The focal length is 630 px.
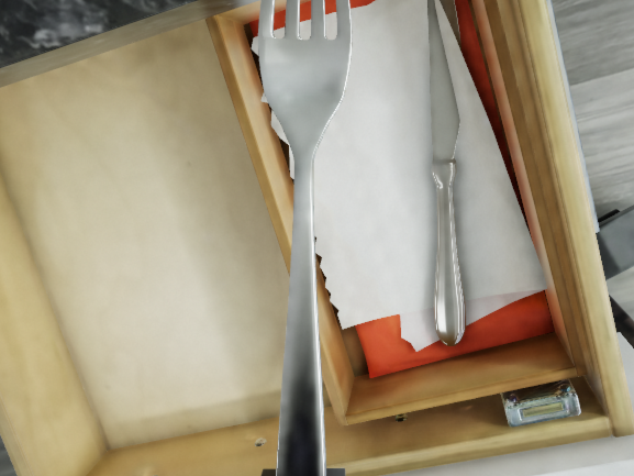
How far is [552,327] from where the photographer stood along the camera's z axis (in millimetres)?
400

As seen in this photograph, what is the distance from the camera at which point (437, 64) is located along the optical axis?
0.372 metres

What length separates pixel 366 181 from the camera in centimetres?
39.9

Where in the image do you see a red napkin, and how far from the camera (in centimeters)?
(377, 351), 42.5 centimeters

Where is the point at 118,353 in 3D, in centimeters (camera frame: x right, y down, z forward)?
(-14.7, 8.6, 46.9)

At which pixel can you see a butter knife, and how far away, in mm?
(445, 110), 378 mm

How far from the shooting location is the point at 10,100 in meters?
0.438

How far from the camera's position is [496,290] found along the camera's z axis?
400mm

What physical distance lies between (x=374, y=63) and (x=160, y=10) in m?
0.160

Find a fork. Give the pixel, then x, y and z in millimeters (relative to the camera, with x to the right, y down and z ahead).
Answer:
(313,82), at (-1, -45, 180)

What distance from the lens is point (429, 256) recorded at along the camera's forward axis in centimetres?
40.3

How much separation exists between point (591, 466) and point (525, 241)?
0.131 meters

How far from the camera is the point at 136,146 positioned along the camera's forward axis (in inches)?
16.94

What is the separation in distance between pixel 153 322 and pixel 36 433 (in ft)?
0.338

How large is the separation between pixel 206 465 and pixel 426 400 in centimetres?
15.7

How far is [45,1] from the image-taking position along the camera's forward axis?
0.867ft

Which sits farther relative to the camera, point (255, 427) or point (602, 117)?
point (602, 117)

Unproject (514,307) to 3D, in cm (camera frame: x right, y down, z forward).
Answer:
(12.8, 4.5, 40.4)

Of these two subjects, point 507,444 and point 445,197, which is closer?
point 507,444

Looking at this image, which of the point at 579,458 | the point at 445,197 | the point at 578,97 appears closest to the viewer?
the point at 579,458
